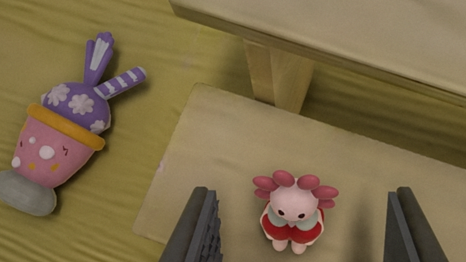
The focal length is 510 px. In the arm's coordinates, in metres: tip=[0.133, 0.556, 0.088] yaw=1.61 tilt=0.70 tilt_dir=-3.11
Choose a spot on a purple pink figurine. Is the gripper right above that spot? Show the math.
Purple pink figurine: pixel (76, 111)
Spot straight below the gripper: (301, 236)
Offset right in the picture ≈ -0.120 m
Offset up in the picture ≈ 0.074 m
Picture right, in the arm's axes = (cos(yaw), sin(yaw)) = (cos(1.61), sin(1.61)) = (-0.039, 0.999)
Picture up, in the arm's axes = (-sin(yaw), cos(yaw)) = (-0.999, -0.039)
Move = offset right × picture right + offset up × picture up = -0.120 × (-0.039, 0.999) + 0.074 × (-0.999, -0.039) = (-0.069, -0.123) m
Goal = tip + move = (0.133, 0.556) + (-0.069, -0.123) = (0.064, 0.433) m
Distance to move = √((-0.069)² + (-0.123)²) = 0.141 m
Lined up (within 0.02 m)? 0.141 ≥ 0.02, so no
